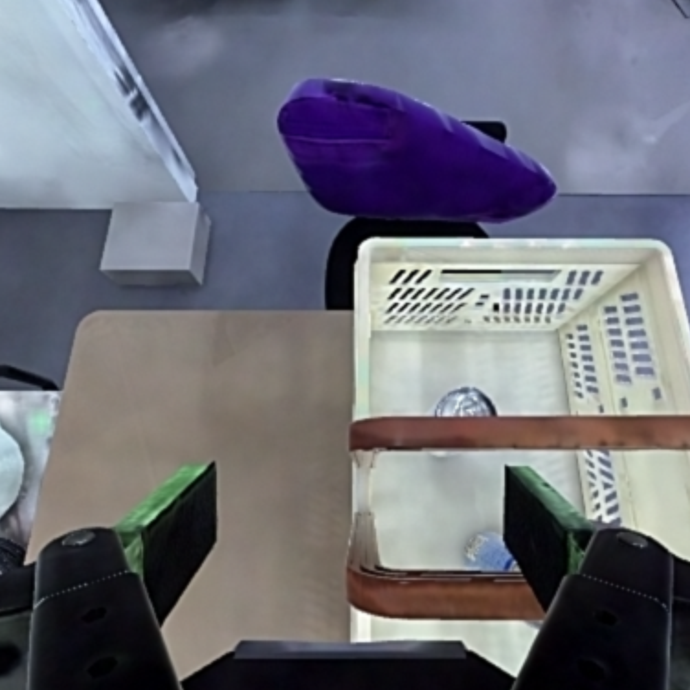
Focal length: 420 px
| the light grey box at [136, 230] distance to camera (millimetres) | 1467 |
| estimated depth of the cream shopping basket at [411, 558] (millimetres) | 432 |
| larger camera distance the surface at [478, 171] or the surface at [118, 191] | surface at [118, 191] |
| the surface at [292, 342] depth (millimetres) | 516 |
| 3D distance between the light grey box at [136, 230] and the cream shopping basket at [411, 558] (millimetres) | 1436 |
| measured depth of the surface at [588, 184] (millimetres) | 1576 |
